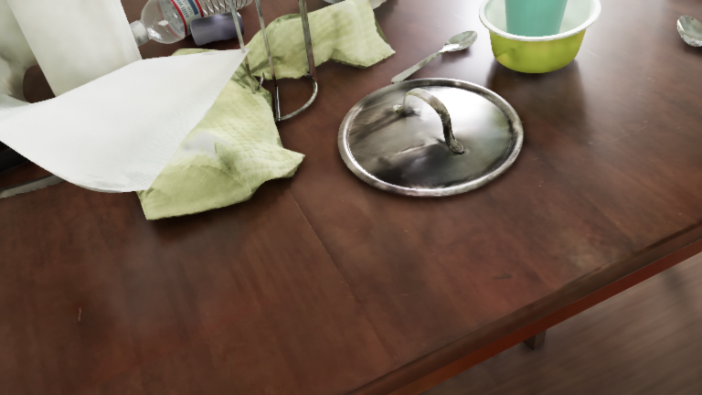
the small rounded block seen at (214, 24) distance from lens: 874 mm
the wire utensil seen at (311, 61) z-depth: 771 mm
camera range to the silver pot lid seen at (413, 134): 687 mm
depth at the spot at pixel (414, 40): 844 mm
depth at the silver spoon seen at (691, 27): 782 mm
